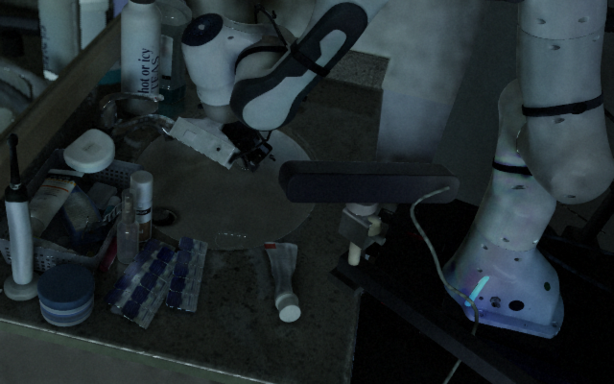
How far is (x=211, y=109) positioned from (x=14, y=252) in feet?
1.256

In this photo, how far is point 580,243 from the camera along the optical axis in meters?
1.325

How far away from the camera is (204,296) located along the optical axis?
3.240ft

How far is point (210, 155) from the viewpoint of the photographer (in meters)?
1.092

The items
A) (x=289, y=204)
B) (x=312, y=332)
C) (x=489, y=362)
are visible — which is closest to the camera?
(x=489, y=362)

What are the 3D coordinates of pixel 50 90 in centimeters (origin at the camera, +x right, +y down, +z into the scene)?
(-41.9, -16.5, 107.6)

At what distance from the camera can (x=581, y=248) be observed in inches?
53.95

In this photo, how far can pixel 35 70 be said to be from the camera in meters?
1.010

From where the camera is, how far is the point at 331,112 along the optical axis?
146.1 cm

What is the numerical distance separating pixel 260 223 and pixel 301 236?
21.7 centimetres

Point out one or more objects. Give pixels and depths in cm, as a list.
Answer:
- blue striped jar (73,303): 87.4 cm
- toothpaste tube (281,256): 106.0 cm
- white orange tube (54,192): 102.9 cm
- electric toothbrush (21,266): 90.2 cm

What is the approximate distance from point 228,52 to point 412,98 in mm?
689

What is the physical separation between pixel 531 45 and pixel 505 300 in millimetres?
462

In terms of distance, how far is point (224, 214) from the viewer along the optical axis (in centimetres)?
134.9

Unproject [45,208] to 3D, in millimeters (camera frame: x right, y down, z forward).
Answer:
(-398, 26, 1003)

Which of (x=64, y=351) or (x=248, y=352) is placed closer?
(x=248, y=352)

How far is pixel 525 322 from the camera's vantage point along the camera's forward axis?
1142mm
